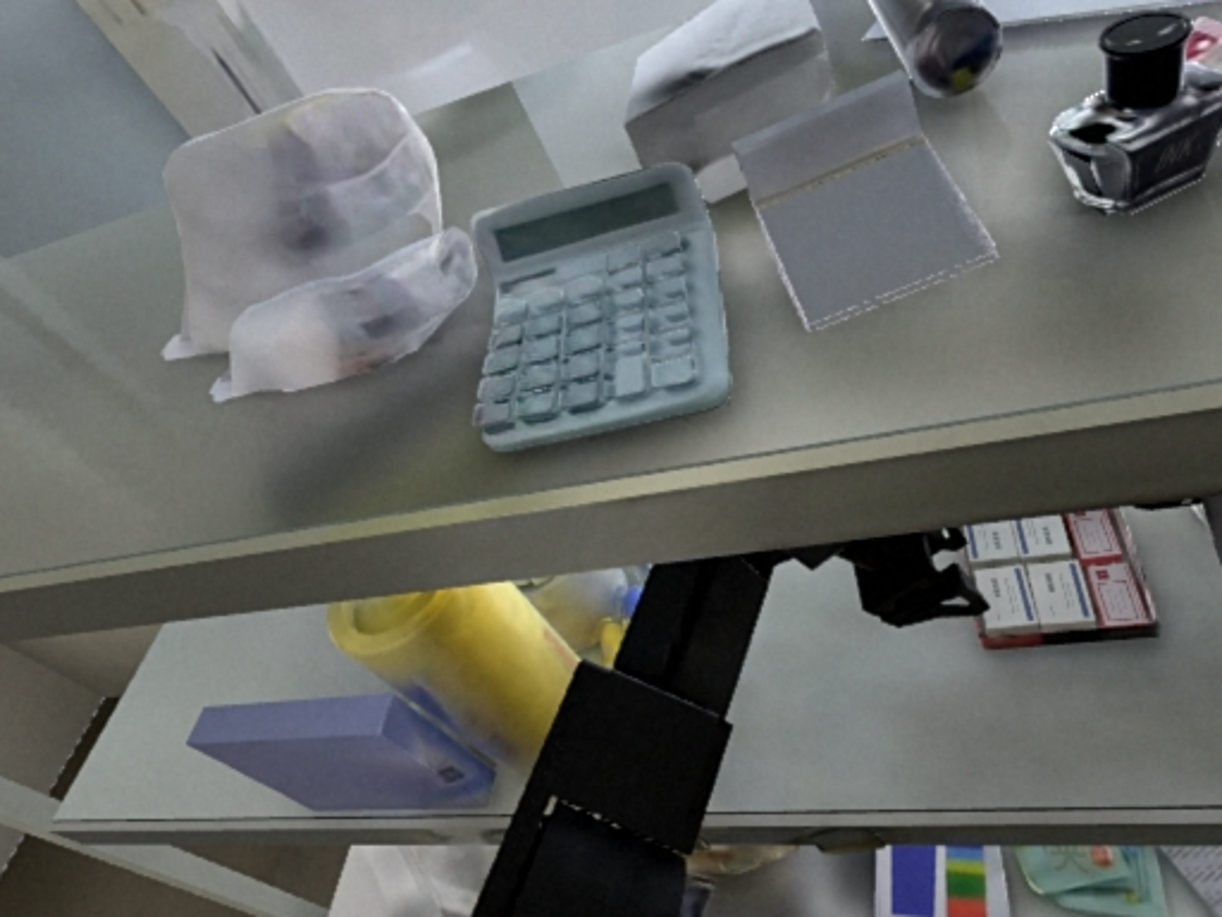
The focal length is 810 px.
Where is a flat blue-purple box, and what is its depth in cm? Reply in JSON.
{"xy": [406, 762], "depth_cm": 65.2}
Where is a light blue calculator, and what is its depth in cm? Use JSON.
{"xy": [645, 282], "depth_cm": 39.3}
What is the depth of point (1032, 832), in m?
0.58
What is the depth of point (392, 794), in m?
0.72
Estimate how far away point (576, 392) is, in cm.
36.3
